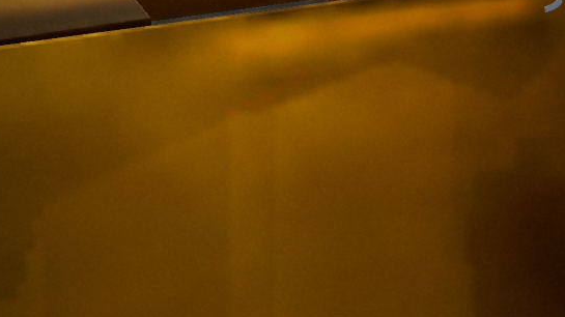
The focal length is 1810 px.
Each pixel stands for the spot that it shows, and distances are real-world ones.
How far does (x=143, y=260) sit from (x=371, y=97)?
85mm

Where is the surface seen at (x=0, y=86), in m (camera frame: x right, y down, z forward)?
(-0.080, -0.021, 0.517)

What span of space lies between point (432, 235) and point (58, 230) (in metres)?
0.120

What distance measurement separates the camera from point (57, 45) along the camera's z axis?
517 millimetres

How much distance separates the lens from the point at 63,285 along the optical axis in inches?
21.45

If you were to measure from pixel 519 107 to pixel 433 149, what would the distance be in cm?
3.0

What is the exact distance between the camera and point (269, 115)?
0.543 metres

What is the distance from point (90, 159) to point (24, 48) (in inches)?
1.57

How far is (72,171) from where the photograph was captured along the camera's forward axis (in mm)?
532

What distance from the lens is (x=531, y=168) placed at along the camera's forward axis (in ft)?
1.886

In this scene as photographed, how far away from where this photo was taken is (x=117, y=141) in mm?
533

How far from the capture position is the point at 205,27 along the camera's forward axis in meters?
0.527

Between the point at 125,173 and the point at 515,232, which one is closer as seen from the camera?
the point at 125,173

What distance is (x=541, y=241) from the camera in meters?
0.586

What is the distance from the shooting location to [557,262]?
591 mm

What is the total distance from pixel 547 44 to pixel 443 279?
0.271 ft

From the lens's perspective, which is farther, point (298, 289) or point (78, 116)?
point (298, 289)

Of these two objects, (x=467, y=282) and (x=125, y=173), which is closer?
(x=125, y=173)

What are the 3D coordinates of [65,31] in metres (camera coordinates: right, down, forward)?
(-0.062, -0.036, 0.520)

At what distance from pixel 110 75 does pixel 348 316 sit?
11.5 centimetres

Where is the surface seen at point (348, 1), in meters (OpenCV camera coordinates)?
(0.020, -0.047, 0.537)
